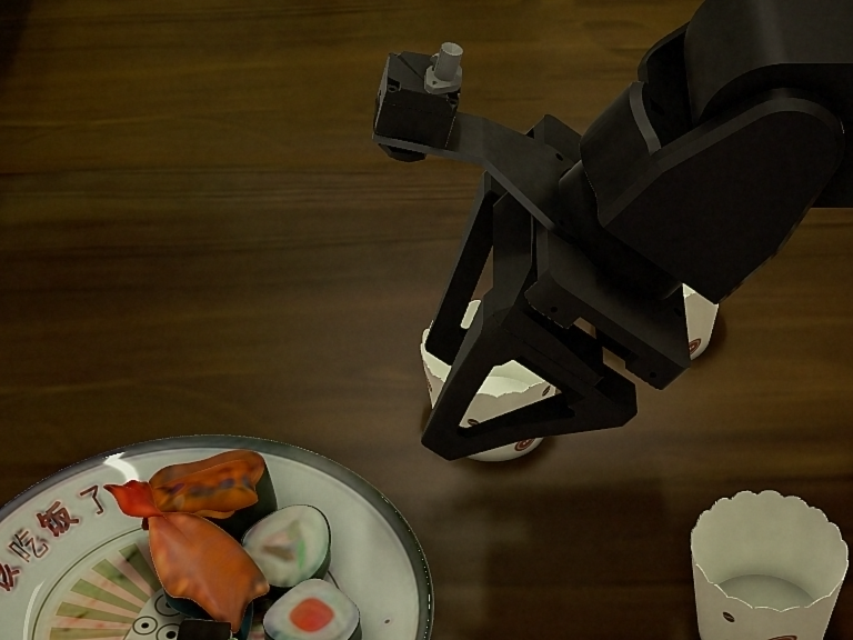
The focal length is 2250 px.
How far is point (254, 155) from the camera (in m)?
1.123
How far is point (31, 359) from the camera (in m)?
1.008
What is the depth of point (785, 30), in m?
0.737
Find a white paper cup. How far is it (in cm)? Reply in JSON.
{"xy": [782, 563], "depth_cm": 88.5}
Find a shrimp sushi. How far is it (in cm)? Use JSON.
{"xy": [191, 572], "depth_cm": 85.6}
